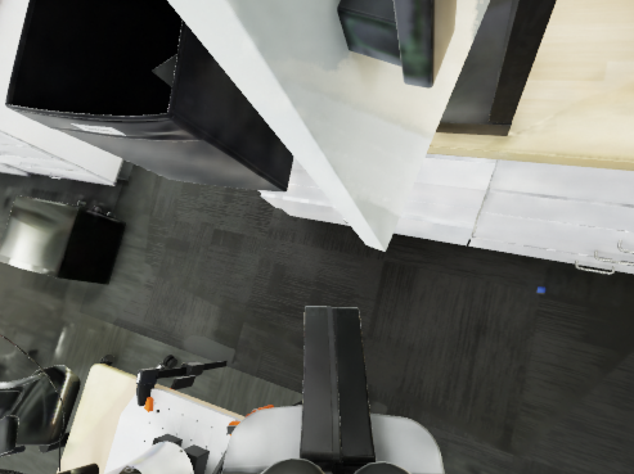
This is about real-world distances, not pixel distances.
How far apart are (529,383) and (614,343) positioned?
0.314 metres

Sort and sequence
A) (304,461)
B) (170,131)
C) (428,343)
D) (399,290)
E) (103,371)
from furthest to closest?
(399,290)
(428,343)
(103,371)
(170,131)
(304,461)

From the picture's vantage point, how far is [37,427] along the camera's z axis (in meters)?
1.252

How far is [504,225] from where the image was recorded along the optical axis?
97.1 centimetres

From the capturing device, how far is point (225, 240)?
1802mm

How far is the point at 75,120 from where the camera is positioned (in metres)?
0.486

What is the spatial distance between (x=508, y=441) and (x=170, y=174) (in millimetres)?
1405

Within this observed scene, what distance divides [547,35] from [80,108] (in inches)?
33.55

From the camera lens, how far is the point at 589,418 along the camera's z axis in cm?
112.6

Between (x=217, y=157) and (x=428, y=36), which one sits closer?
(x=428, y=36)

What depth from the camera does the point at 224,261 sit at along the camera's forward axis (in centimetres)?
177.2

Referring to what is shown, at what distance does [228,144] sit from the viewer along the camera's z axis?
0.520 meters

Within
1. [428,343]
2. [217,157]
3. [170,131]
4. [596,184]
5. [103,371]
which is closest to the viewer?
[170,131]

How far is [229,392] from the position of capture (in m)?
1.575

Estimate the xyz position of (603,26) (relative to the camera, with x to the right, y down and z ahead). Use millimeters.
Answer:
(505, -366, 623)

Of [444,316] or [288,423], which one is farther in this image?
[444,316]

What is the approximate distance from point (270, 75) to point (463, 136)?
658 mm

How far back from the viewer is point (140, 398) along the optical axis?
784mm

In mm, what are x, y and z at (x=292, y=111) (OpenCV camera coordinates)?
(-6, -31, 89)

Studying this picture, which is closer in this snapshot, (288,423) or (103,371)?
(288,423)

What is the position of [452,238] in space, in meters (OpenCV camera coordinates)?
(0.498, 0.013, 1.256)

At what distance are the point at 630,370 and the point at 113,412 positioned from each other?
1.615m

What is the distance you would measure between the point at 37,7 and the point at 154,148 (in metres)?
0.263
